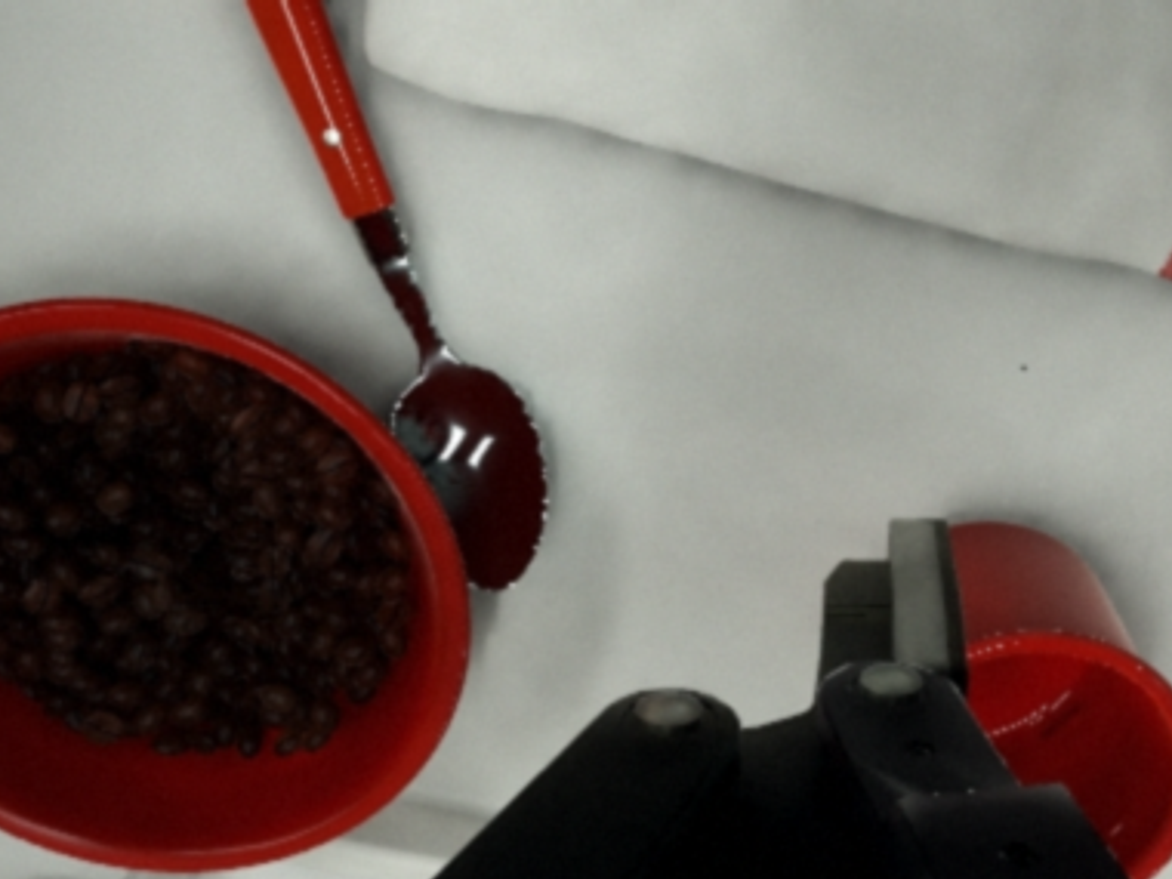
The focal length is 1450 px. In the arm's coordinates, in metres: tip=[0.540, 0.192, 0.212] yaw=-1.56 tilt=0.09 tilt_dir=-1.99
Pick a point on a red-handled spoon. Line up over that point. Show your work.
Red-handled spoon: at (479, 408)
Where the gripper would land: (891, 184)
Gap right in the image ~ -0.110 m
Gap up in the image ~ -0.065 m
Image right, in the arm's axes = (cos(yaw), sin(yaw)) = (cos(-1.56), sin(-1.56)) = (0.011, -1.000)
Image up, in the arm's axes = (-sin(yaw), cos(yaw)) = (1.000, 0.011)
Move = gap right * image right + gap up * image up = -0.110 * (0.011, -1.000) + (-0.065) * (1.000, 0.011) = (-0.066, 0.109) m
New position = tip + move = (0.540, 0.192) + (-0.066, 0.109) = (0.474, 0.301) m
Length of the move = sqrt((-0.066)**2 + 0.109**2) = 0.127 m
Lined up to begin with (within 0.02 m)? 0.127 >= 0.02, so no
